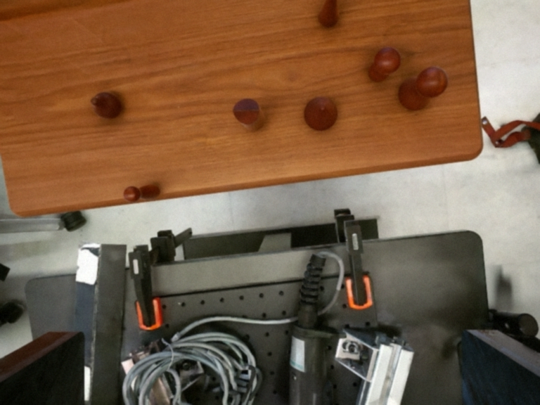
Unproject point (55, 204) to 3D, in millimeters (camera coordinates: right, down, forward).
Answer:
(-274, 2, 500)

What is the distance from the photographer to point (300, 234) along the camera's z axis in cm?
120.0

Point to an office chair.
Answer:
(74, 221)

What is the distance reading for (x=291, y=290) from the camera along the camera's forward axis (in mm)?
489

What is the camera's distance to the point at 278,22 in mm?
463

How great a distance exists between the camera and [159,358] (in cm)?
44.2

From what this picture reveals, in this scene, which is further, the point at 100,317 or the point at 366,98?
the point at 100,317

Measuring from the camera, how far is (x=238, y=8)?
18.31 inches

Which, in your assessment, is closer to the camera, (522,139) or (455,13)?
(455,13)

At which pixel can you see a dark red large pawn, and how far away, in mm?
(425, 85), 390 mm

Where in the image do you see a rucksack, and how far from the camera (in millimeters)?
(531,133), 1142 millimeters

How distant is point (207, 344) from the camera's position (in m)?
0.468

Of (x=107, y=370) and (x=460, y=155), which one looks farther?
(x=107, y=370)

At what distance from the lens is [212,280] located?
19.96 inches

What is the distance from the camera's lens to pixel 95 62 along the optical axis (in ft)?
1.582

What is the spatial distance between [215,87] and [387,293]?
1.096 ft

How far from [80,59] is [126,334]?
35.8 cm

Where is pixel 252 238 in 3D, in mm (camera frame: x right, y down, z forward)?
(-56, 112, 1212)

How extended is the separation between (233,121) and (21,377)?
16.92 inches

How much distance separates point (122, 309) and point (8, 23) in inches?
15.25
